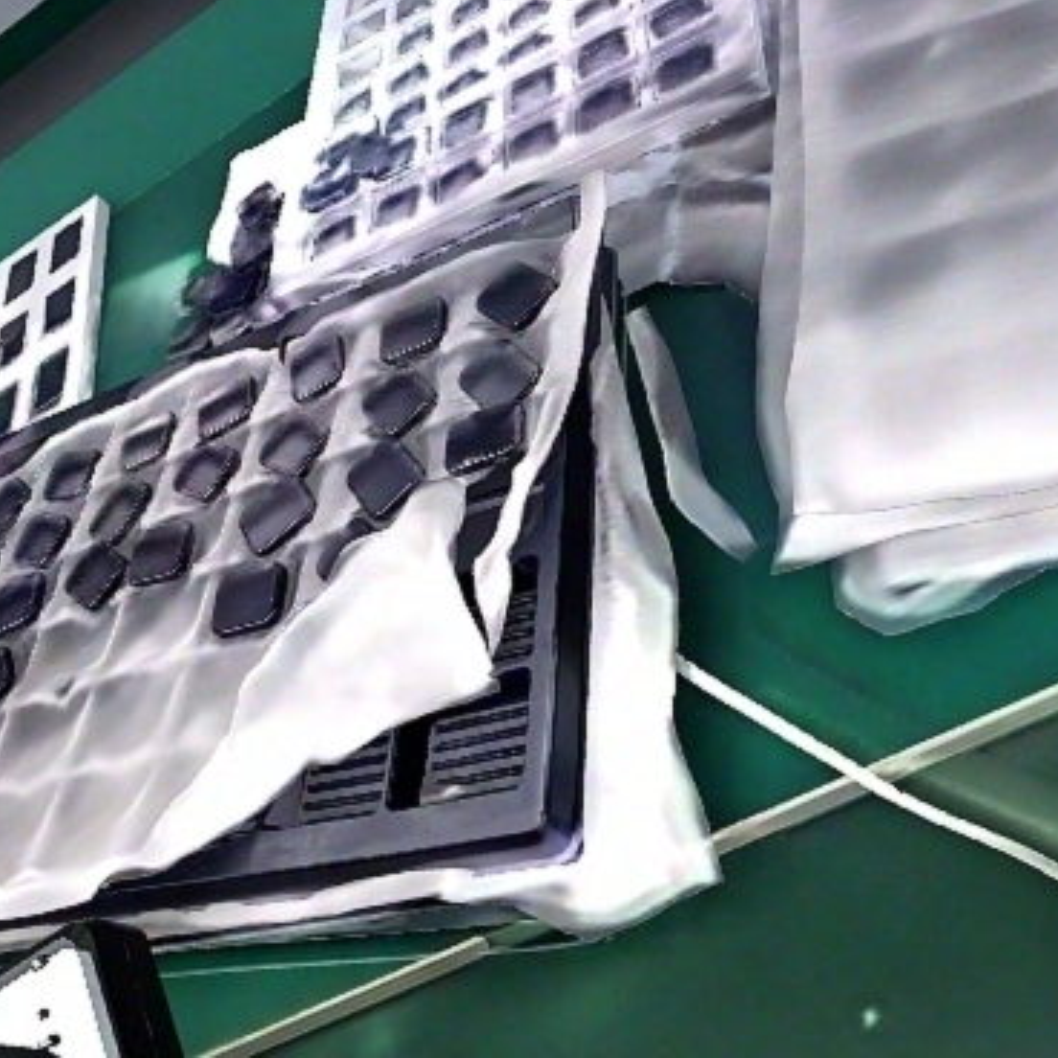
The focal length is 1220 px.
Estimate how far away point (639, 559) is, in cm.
56.9
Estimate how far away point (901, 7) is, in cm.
66.7
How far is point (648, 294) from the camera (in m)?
0.724
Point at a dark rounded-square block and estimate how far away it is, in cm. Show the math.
Position in the image: (530, 297)
Edges: (497, 322), (534, 267)
Apparent span = √((534 − 497)² + (322 − 267)²) = 66 px
Physical span ≈ 4.0 cm
Distance from the camera = focal length × physical span / apparent span = 1220 × 4.0 / 66 = 73.9 cm
